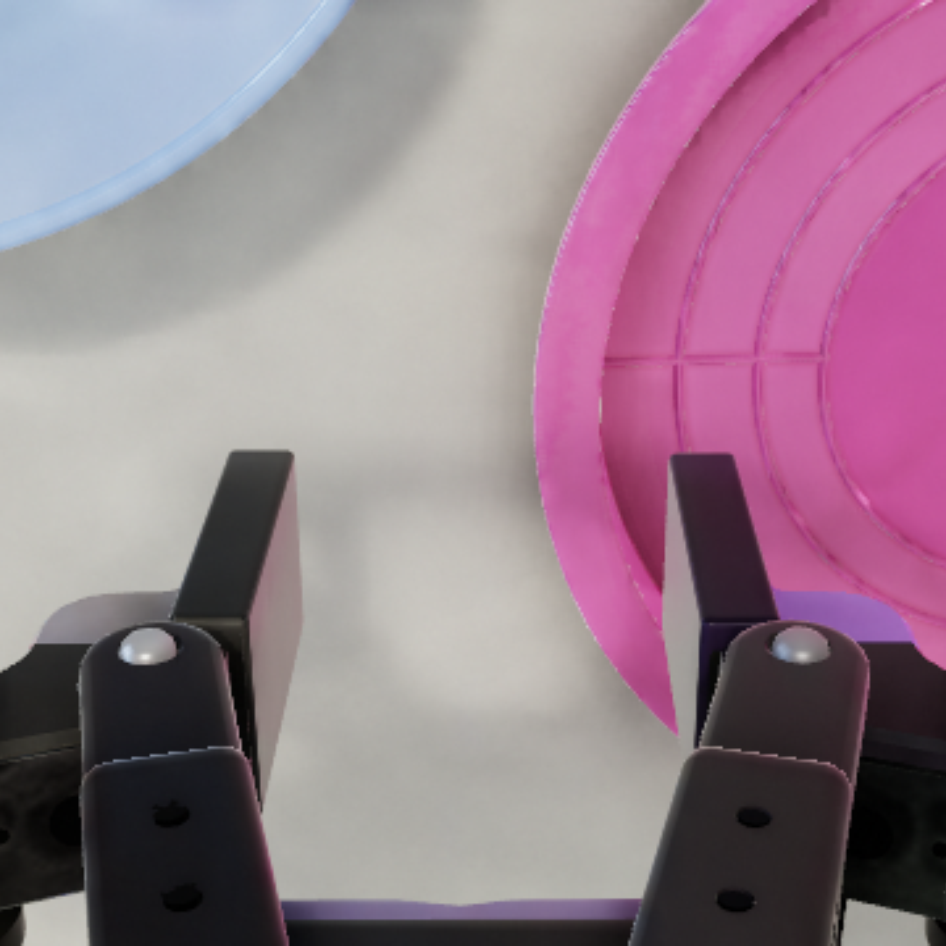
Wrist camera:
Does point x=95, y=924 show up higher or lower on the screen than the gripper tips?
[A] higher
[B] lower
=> B
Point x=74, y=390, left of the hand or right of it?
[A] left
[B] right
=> A
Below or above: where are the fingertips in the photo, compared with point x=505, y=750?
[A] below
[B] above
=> B
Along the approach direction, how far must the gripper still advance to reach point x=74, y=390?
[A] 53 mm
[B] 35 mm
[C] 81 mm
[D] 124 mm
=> C
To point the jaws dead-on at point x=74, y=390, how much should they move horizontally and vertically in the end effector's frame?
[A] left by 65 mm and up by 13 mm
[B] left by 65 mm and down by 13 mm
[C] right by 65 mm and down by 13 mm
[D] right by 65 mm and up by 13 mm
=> B
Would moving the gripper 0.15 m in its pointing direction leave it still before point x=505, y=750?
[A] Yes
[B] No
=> B
